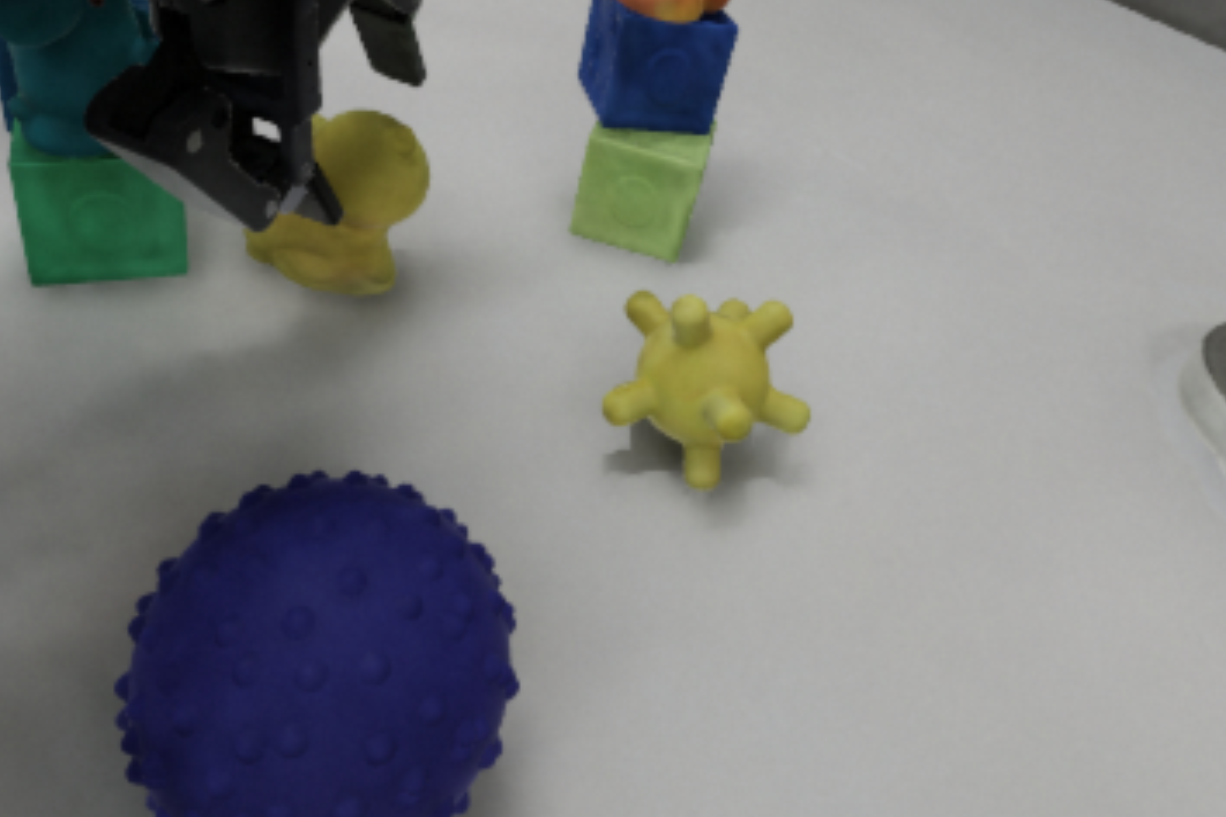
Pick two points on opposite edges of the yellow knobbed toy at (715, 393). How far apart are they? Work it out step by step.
Actual span ≈ 6.7 cm
Endpoints: (617, 386), (806, 401)
Span in pixels = √((806 - 617)² + (401 - 386)²) = 190 px
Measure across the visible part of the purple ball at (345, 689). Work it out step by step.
Actual span ≈ 7.8 cm
Endpoints: (128, 629), (498, 731)
Span in pixels = √((498 - 128)² + (731 - 629)²) = 384 px
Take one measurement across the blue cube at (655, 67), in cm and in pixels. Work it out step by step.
Actual span ≈ 5.0 cm
Endpoints: (647, 131), (662, 21)
Span in pixels = √((662 - 647)² + (131 - 21)²) = 111 px
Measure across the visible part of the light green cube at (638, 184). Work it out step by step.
Actual span ≈ 5.7 cm
Endpoints: (623, 248), (652, 132)
Span in pixels = √((652 - 623)² + (248 - 132)²) = 120 px
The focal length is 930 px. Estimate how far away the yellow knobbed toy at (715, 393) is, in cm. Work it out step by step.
Distance = focal length × actual span / span in pixels = 930 × 6.7 / 190 = 32.8 cm
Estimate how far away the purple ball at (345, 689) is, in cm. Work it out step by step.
Distance = focal length × actual span / span in pixels = 930 × 7.8 / 384 = 18.9 cm
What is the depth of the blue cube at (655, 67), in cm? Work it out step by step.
Distance = focal length × actual span / span in pixels = 930 × 5.0 / 111 = 41.9 cm
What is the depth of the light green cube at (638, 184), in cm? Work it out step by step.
Distance = focal length × actual span / span in pixels = 930 × 5.7 / 120 = 44.2 cm
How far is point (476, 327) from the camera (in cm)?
38.0
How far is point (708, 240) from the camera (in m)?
0.468
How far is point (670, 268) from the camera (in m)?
0.441
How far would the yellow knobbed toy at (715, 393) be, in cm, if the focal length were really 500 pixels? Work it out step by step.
Distance = focal length × actual span / span in pixels = 500 × 6.7 / 190 = 17.6 cm
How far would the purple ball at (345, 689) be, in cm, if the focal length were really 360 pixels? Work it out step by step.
Distance = focal length × actual span / span in pixels = 360 × 7.8 / 384 = 7.3 cm
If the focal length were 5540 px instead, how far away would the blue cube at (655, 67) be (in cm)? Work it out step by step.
Distance = focal length × actual span / span in pixels = 5540 × 5.0 / 111 = 249.5 cm
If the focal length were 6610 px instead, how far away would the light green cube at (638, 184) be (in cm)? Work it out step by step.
Distance = focal length × actual span / span in pixels = 6610 × 5.7 / 120 = 314.0 cm
